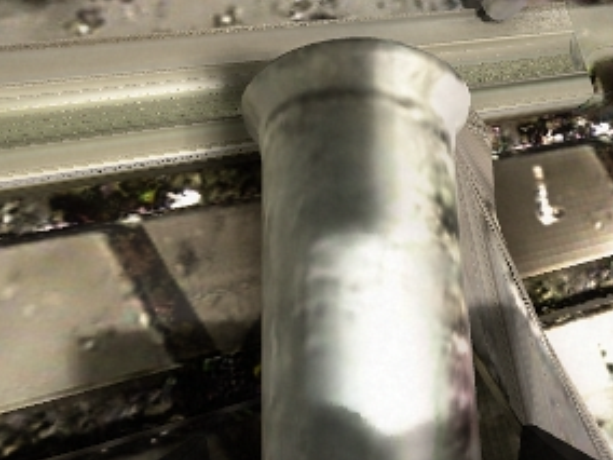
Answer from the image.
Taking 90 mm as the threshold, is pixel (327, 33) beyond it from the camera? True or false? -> true
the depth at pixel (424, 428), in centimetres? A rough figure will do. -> The camera is 8 cm from pixel (424, 428).
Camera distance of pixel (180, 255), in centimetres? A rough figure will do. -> 13 cm.
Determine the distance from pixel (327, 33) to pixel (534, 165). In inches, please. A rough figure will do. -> It comes to 3 in.
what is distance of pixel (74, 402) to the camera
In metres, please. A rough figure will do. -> That's 0.14 m.
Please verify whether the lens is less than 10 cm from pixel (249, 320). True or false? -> false
